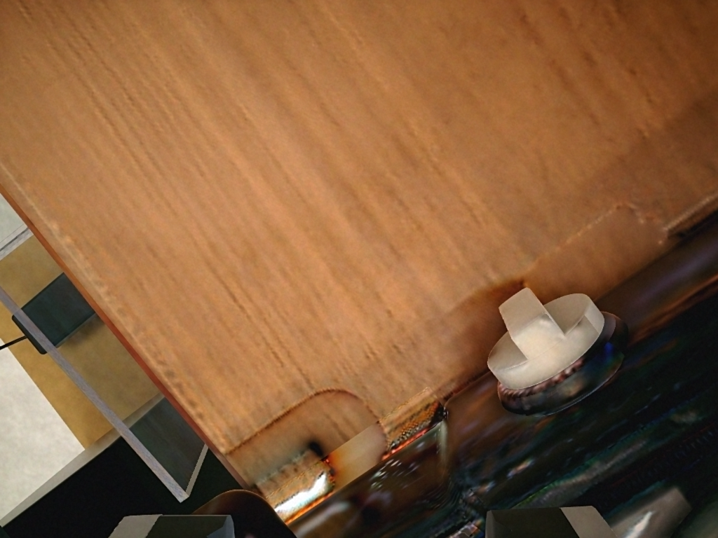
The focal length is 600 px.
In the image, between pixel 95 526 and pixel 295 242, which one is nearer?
pixel 295 242

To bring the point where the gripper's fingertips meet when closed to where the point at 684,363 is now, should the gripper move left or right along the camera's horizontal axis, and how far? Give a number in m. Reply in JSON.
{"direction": "right", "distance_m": 0.061}

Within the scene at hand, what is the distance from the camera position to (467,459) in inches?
5.02

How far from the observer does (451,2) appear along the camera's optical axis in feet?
0.48

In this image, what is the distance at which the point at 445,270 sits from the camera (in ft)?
0.52

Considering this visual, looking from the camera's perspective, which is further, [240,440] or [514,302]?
[240,440]

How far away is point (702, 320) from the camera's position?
0.376 ft

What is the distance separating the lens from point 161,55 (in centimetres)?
15.7

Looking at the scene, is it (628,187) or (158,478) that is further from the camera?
(158,478)

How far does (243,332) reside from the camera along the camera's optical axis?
167 millimetres

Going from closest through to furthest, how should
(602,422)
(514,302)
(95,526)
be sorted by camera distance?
(602,422) → (514,302) → (95,526)

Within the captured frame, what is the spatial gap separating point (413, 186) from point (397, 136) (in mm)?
13

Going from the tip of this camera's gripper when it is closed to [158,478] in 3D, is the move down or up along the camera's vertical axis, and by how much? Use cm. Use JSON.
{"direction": "down", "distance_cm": 11.6}

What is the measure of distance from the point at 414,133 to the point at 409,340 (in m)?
0.06

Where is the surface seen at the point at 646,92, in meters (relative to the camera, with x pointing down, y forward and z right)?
(-0.043, 0.145, 0.069)

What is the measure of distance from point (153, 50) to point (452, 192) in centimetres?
8.6

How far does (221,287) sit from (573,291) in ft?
0.31

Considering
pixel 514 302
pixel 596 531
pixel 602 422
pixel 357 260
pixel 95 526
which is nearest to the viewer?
pixel 596 531

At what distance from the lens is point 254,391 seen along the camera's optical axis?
0.558 feet

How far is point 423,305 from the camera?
160 millimetres

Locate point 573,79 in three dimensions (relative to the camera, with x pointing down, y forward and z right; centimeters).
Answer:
(-4.6, 14.6, 5.2)

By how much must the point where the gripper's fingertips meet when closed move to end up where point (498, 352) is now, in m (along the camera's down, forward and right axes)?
(-0.023, 0.049, 0.032)

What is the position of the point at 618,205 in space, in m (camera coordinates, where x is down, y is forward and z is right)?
(-0.016, 0.150, 0.065)

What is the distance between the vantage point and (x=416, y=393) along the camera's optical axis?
16.5 cm

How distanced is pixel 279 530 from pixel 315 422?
35 mm

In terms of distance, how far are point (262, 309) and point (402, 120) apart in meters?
0.06

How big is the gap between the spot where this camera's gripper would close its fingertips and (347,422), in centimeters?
8.0
